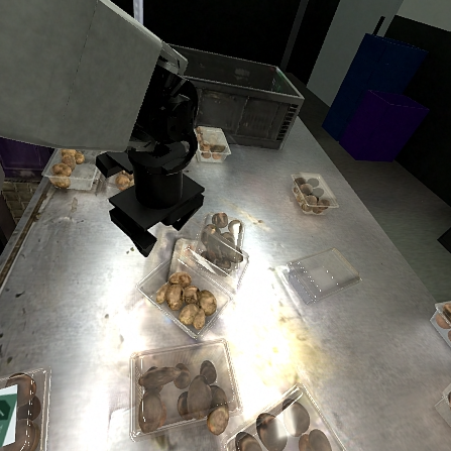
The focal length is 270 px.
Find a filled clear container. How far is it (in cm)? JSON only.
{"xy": [159, 386], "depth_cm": 38.9}
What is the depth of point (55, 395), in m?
0.42
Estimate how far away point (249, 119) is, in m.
1.07
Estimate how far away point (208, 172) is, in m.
0.94
